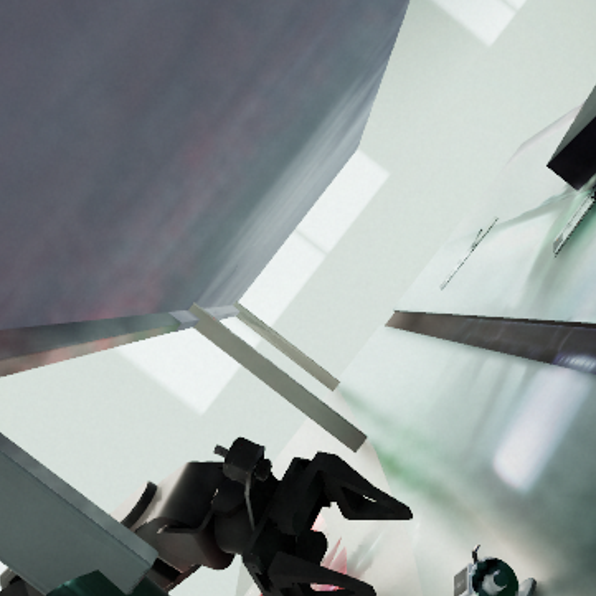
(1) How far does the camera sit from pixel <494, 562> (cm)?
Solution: approximately 122.3 cm
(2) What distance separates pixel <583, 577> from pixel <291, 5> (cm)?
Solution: approximately 55.5 cm
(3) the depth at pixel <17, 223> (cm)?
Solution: approximately 97.1 cm
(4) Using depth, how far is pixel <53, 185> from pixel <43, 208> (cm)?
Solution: approximately 2.9 cm
